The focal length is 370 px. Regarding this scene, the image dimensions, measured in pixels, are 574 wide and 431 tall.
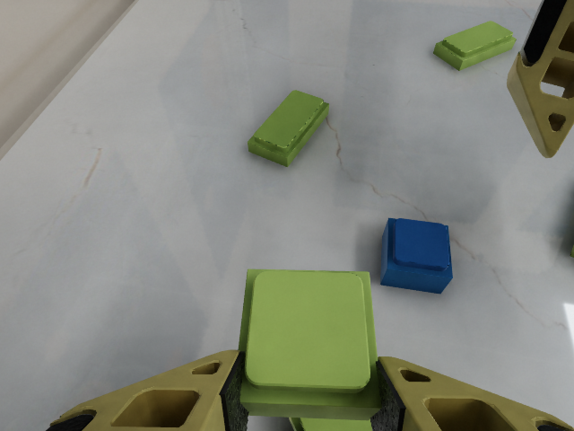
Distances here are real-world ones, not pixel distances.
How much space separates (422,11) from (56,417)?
0.435 m

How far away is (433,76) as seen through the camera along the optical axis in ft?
1.021

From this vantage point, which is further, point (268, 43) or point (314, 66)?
point (268, 43)

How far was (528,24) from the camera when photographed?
357 mm

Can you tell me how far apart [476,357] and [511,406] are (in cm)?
13.1

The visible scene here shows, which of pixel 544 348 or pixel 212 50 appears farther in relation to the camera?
pixel 212 50

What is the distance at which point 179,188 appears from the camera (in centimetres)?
24.6

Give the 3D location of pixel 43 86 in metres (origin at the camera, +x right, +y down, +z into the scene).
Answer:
(-0.218, -0.115, 0.333)

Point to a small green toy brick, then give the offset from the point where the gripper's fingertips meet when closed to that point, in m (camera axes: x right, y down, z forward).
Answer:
(315,350), offset (0.001, -0.011, -0.013)

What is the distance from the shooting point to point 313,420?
144mm

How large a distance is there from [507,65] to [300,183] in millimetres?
220

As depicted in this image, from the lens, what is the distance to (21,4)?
11.79 inches

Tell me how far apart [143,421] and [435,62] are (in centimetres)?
34.3

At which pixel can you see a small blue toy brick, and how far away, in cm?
(403, 267), 18.7 cm

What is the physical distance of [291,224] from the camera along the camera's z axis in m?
0.227

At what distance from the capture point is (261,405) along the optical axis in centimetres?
8.1

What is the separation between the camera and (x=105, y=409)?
2.44 inches

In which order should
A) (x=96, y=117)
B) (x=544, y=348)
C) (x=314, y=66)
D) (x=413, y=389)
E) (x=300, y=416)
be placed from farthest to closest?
(x=314, y=66) → (x=96, y=117) → (x=544, y=348) → (x=300, y=416) → (x=413, y=389)

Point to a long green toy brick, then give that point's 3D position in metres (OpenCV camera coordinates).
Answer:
(278,139), at (-0.006, -0.051, 0.249)

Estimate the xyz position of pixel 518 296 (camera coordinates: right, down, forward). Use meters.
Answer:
(0.123, 0.043, 0.197)
